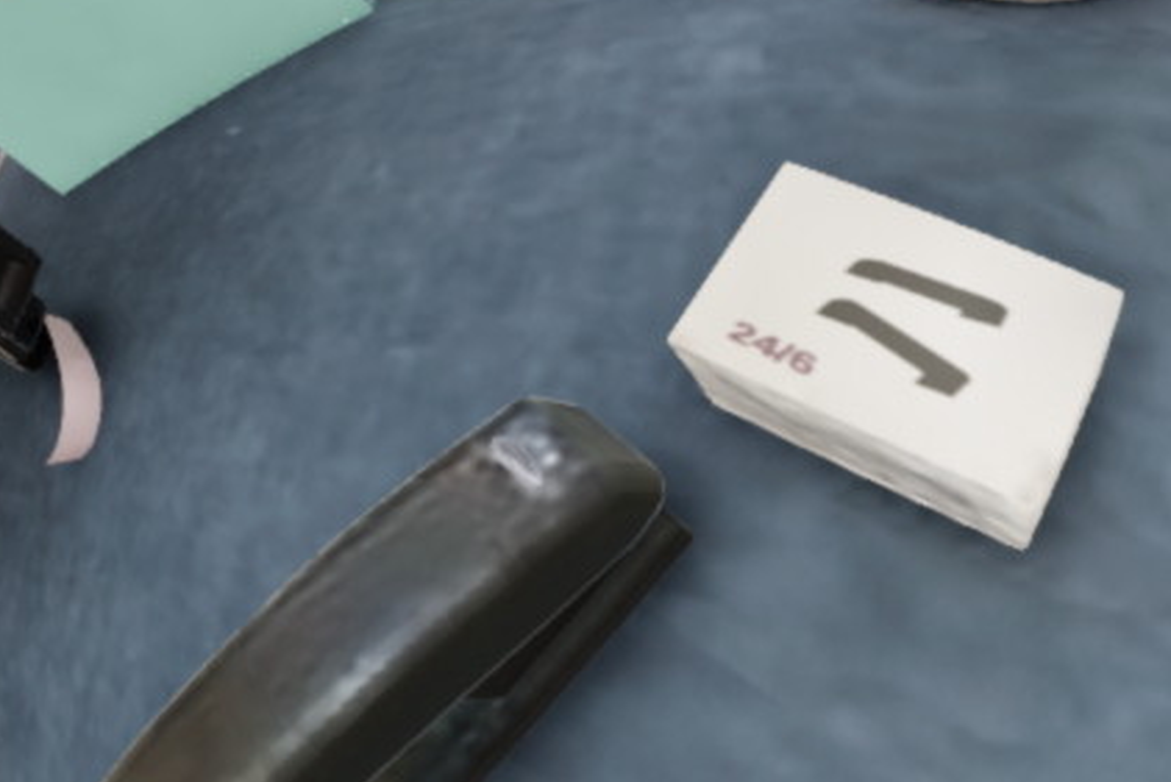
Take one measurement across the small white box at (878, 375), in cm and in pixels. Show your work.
Actual size: about 4.3 cm
Edges: (837, 464), (951, 221)
Apparent size = sqrt((951 - 837)^2 + (464 - 221)^2) = 268 px
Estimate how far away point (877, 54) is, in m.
0.179
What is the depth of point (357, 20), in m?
0.255
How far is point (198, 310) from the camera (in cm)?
21.6
